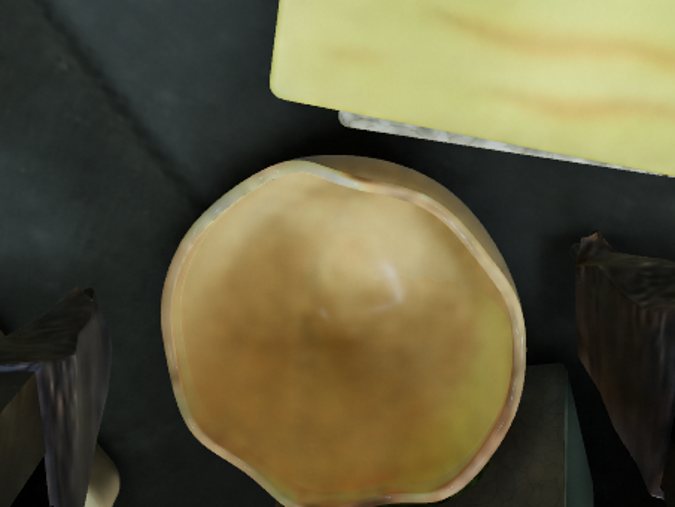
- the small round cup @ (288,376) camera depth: 6 inches
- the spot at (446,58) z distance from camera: 4 inches
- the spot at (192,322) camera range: 6 inches
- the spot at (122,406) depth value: 7 inches
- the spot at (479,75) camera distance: 4 inches
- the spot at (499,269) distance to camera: 5 inches
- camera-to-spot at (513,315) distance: 5 inches
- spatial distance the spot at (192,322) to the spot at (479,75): 2 inches
